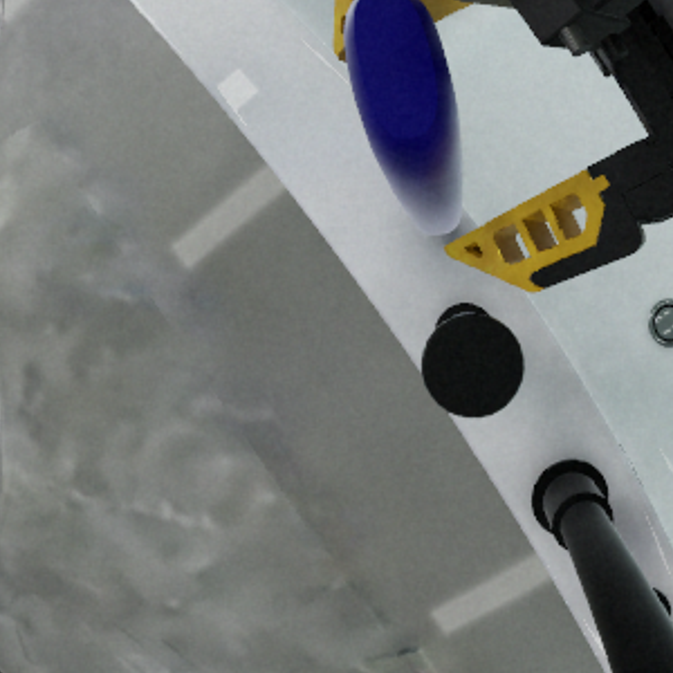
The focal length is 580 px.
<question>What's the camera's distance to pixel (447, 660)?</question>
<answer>Approximately 89.7 cm.</answer>
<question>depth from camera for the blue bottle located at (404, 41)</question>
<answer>Maybe 13.4 cm.</answer>
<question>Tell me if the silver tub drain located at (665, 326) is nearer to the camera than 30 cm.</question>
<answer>no</answer>
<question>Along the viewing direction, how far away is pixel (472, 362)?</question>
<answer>Looks like 12.5 cm.</answer>
